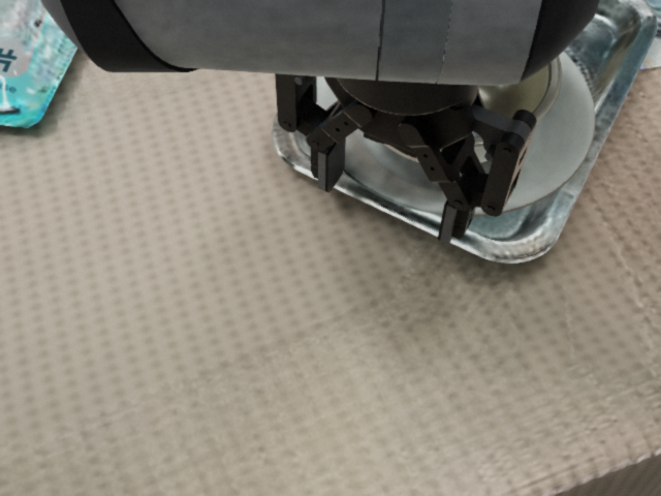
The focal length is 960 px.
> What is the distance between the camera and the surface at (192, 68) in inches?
13 inches
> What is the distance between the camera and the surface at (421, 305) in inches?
22 inches
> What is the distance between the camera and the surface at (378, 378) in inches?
21 inches
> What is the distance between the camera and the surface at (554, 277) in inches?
23 inches
